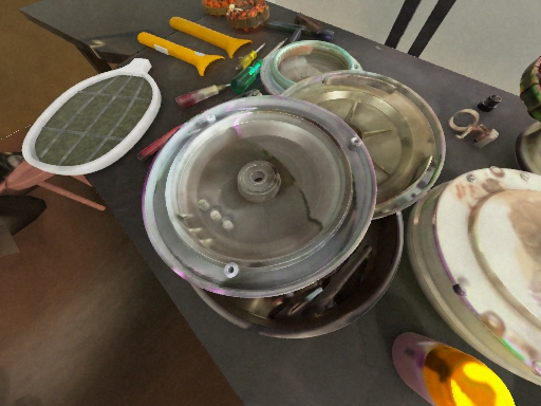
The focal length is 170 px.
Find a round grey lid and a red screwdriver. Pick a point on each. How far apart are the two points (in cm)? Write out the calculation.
Round grey lid: pixel (304, 179), depth ~ 16.6 cm
Red screwdriver: pixel (187, 102), depth ~ 32.6 cm
Difference in the image plane ~ 25.5 cm
Depth difference = 32.6 - 16.6 = 16.0 cm
Distance = sqrt(difference in the image plane**2 + depth difference**2) = sqrt(25.5**2 + 16.0**2) = 30.1 cm
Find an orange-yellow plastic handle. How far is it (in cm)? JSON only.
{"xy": [200, 65], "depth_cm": 37.5}
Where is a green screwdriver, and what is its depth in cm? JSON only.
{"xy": [237, 86], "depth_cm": 33.2}
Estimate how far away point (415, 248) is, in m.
0.182
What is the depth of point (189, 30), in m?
0.439
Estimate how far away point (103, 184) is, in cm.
26.5
